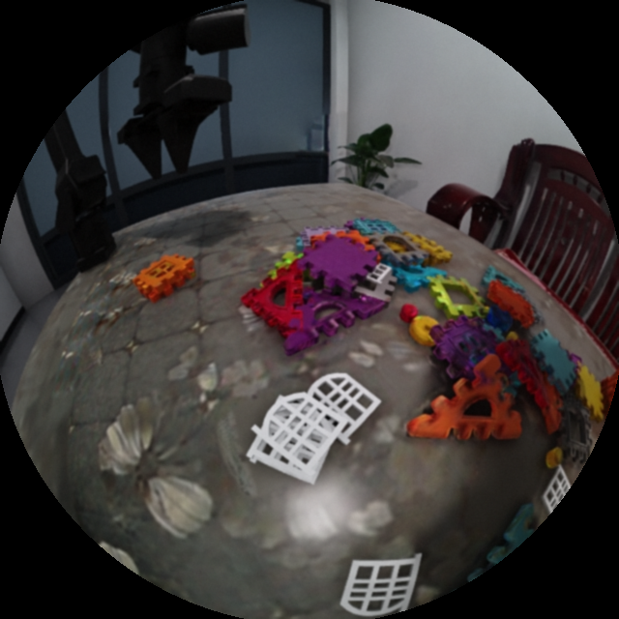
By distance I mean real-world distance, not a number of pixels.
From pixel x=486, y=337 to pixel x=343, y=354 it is 10 cm.
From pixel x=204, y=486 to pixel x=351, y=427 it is 7 cm.
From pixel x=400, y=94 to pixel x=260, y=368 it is 191 cm.
